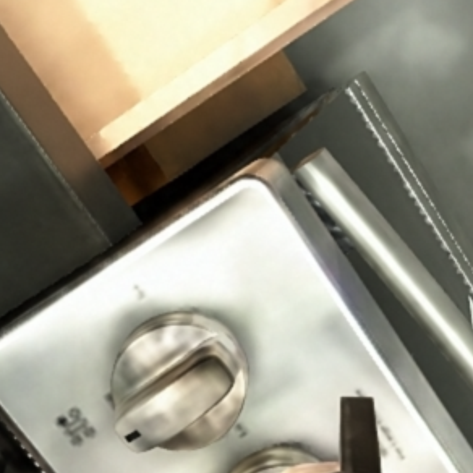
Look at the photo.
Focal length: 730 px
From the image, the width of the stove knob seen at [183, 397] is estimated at 5.0 centimeters.
